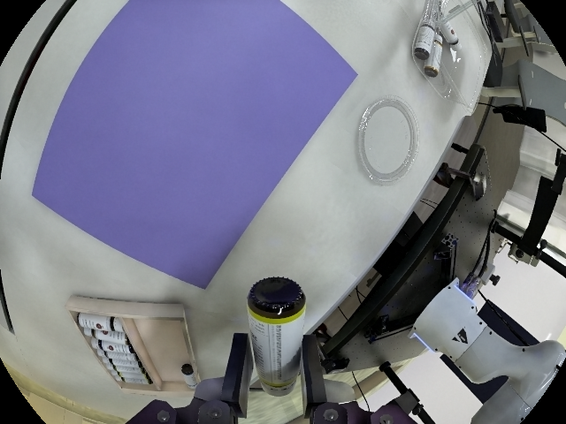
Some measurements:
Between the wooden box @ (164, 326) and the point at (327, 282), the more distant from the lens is the point at (327, 282).
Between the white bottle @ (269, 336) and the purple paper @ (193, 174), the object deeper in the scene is the purple paper.
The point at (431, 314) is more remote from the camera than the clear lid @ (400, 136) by 9.2 cm.
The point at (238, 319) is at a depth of 29.9 cm.
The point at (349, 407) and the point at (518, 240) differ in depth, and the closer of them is the point at (349, 407).
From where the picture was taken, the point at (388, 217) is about 32.1 cm away.
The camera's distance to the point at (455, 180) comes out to 35.6 cm.
